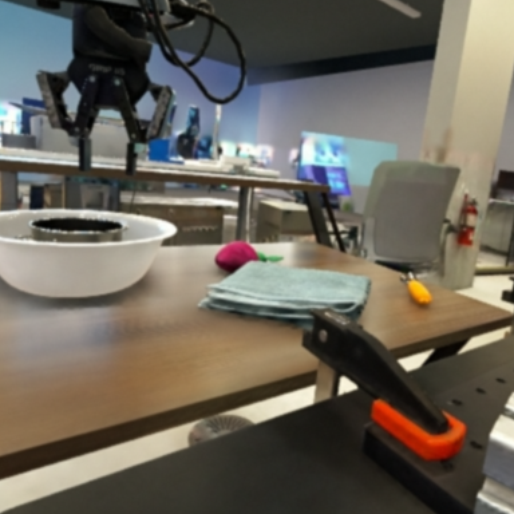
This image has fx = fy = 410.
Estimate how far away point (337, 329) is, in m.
0.232
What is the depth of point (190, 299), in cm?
46.5
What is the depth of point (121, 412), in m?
0.255
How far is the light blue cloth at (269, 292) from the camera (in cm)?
45.3
